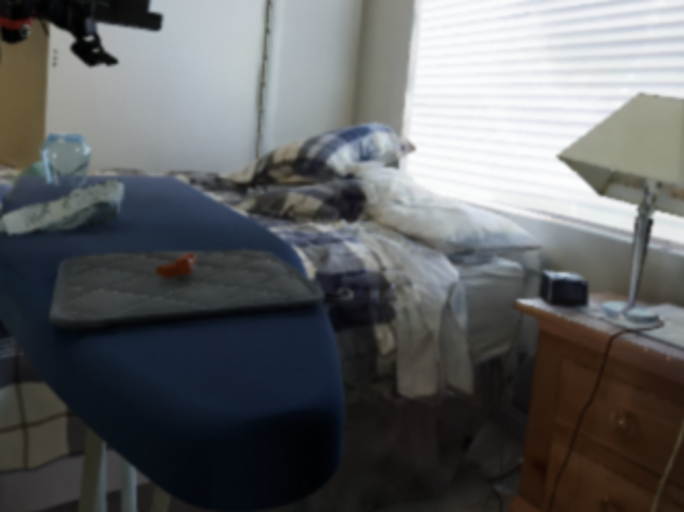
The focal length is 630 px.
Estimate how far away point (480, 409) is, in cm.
193.8
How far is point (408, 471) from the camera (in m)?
1.831
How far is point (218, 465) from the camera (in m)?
0.333
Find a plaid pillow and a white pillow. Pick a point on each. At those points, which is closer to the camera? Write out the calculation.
Plaid pillow: pixel (333, 157), depth ≈ 264.0 cm
White pillow: pixel (443, 230), depth ≈ 187.9 cm
Compare the depths: 187.9 < 264.0
Closer to the camera: white pillow
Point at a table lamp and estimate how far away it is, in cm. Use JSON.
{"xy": [614, 160], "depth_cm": 140.5}
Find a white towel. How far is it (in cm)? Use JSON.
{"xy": [98, 211], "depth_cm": 82.9}
